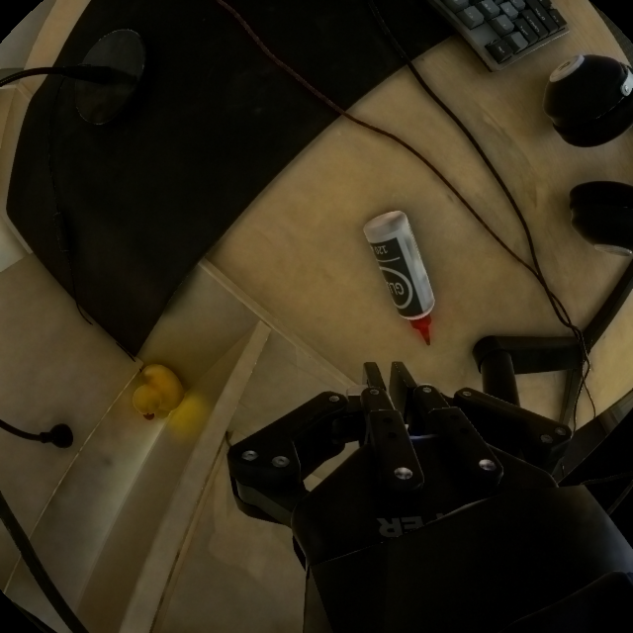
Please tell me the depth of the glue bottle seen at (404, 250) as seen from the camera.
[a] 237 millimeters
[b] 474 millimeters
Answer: [a]
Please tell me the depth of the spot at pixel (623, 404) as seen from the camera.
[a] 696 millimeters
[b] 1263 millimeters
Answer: [a]
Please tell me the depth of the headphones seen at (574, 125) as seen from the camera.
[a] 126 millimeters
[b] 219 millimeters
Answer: [a]
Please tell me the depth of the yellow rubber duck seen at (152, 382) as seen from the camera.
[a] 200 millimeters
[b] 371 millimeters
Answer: [b]
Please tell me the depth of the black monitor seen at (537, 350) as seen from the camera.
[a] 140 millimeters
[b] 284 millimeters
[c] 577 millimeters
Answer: [b]
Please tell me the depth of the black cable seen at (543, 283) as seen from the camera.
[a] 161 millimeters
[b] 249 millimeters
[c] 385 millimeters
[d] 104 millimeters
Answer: [b]
